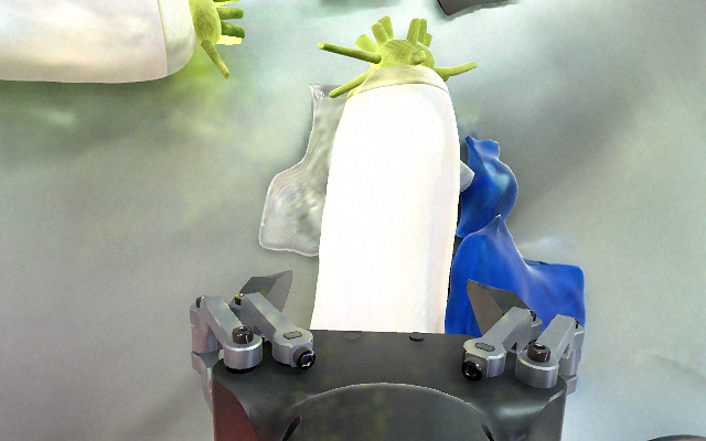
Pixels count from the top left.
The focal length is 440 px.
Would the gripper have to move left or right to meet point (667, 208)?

right

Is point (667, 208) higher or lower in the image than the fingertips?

higher

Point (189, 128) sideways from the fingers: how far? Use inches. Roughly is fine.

left: 4

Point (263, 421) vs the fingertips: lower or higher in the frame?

lower

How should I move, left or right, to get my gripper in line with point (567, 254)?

right

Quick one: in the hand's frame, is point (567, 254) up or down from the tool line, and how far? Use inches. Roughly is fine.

down: 1

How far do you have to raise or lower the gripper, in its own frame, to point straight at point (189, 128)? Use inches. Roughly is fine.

up: 3

